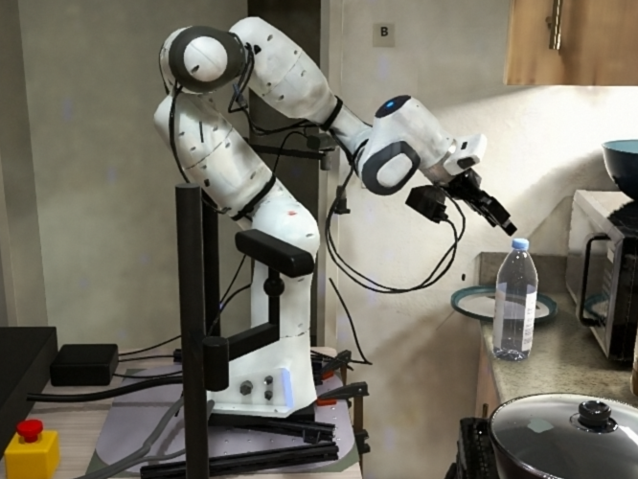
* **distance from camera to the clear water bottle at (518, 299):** 1.58 metres
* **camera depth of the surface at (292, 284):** 1.39 metres
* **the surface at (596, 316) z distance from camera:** 1.67 metres
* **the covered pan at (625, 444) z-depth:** 0.99 metres
